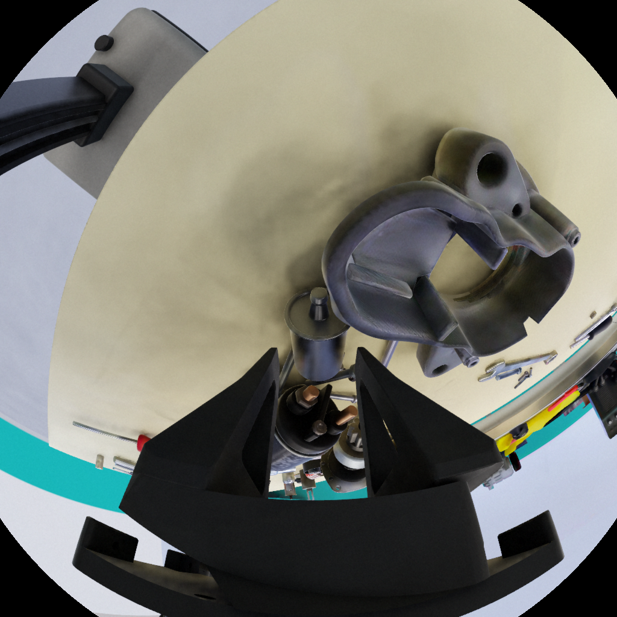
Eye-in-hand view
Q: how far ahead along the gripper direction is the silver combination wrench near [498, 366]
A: About 0.065 m.
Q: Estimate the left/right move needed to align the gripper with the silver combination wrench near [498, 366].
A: 0.195 m to the right.
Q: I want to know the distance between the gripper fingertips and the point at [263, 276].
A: About 0.044 m.
